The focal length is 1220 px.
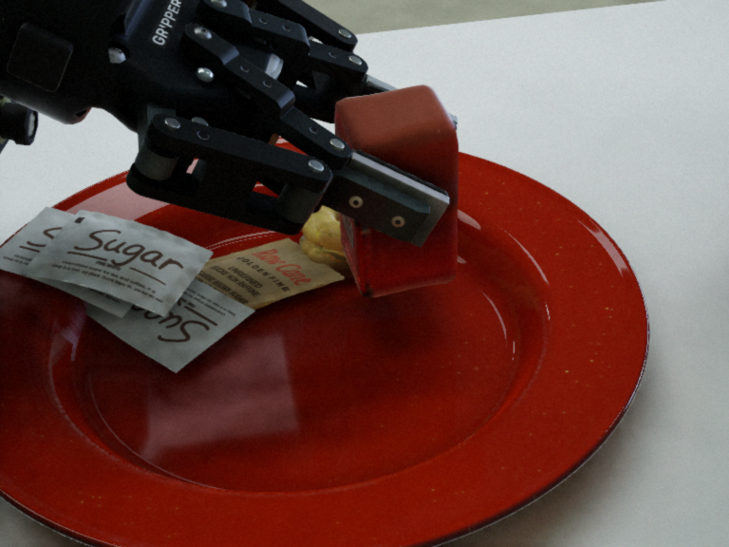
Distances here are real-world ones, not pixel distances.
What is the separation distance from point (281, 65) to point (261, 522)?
166mm

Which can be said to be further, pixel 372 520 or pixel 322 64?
pixel 322 64

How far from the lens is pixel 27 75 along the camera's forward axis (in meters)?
0.387

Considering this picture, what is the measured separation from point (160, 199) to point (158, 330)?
0.305ft

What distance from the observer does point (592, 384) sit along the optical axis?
410mm

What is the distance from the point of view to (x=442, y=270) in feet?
1.492

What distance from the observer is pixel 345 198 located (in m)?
0.410

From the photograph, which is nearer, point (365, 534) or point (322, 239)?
point (365, 534)

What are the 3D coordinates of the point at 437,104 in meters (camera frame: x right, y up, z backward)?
(0.026, 0.060, -0.433)

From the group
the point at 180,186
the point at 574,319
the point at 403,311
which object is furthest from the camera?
the point at 403,311

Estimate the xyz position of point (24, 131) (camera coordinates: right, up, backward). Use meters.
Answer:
(-0.132, 0.055, -0.473)

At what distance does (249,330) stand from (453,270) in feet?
0.272

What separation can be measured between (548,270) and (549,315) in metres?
0.028

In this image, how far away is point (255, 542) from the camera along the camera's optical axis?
356mm

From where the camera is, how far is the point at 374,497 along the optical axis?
0.372m

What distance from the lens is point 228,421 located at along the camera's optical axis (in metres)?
0.430

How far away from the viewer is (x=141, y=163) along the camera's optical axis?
1.227ft
